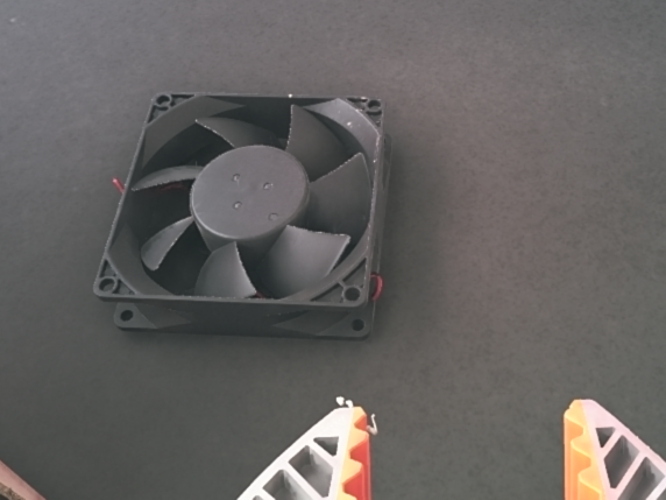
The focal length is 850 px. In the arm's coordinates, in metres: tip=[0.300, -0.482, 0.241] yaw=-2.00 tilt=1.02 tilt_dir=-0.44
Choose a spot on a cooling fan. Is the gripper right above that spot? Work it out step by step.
Cooling fan: pixel (236, 199)
Where the gripper would land: below the image
Offset right in the image ≈ -0.080 m
Offset up in the image ≈ 0.143 m
Image right, in the arm's axes = (cos(yaw), sin(yaw)) = (cos(-2.00), sin(-2.00)) = (-0.416, -0.909)
Image up, in the arm's axes = (-sin(yaw), cos(yaw)) = (0.909, -0.416)
Move = offset right × image right + offset up × image up = -0.080 × (-0.416, -0.909) + 0.143 × (0.909, -0.416) = (0.163, 0.013) m
New position = tip + move = (0.300, -0.482) + (0.163, 0.013) = (0.463, -0.469) m
Length of the move = √(0.163² + 0.013²) = 0.164 m
Lined up (within 0.02 m)? 0.164 ≥ 0.02, so no
